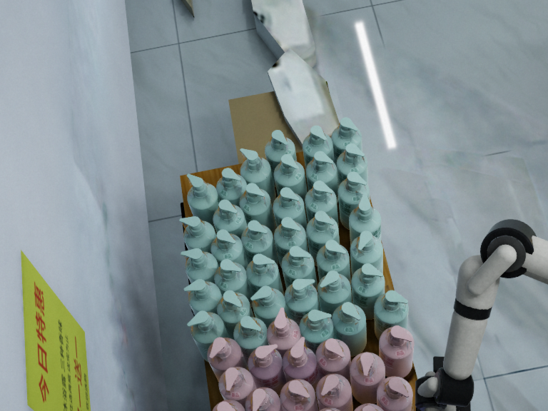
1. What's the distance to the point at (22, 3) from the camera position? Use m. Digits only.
1.97
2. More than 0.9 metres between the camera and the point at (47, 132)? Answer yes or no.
yes
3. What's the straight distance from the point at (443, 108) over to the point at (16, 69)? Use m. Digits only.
1.88
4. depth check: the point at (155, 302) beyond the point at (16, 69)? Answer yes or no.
yes
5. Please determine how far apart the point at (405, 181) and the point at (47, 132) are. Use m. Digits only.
1.53
